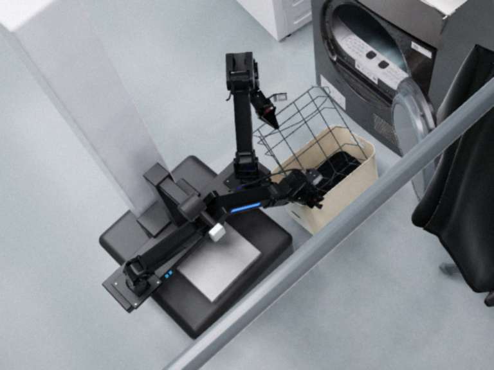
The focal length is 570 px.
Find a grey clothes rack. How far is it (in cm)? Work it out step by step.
Pixel: (410, 169)
Edges: (327, 223), (343, 240)
Apparent span = sqrt((343 - 327)**2 + (240 - 223)**2) = 23 px
Physical span ~ 2.8 cm
Distance from the camera = focal length * physical span / apparent span = 570 * 2.8 / 23 = 69.4 cm
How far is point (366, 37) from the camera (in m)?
2.36
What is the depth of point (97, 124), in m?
1.55
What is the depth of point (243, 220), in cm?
206.7
